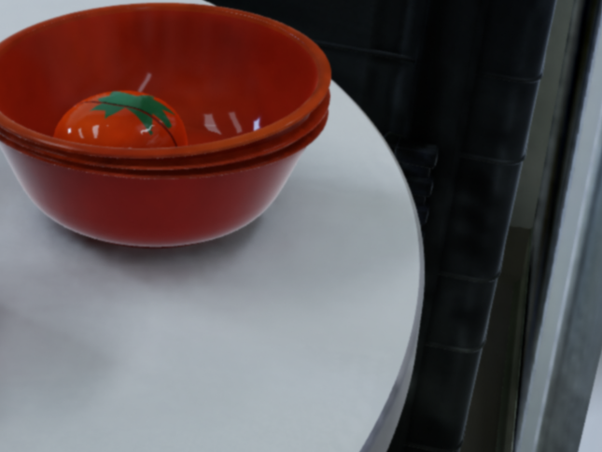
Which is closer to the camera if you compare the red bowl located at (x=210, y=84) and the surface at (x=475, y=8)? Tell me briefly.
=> Should be the red bowl located at (x=210, y=84).
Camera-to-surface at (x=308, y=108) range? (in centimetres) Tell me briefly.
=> Its depth is about 54.9 cm.
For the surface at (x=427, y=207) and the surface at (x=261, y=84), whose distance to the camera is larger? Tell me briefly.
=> The surface at (x=427, y=207) is farther.
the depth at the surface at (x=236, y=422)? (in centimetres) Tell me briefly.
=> 46.8 cm or so.
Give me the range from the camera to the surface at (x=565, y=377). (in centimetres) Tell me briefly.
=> Depth: 121.5 cm.
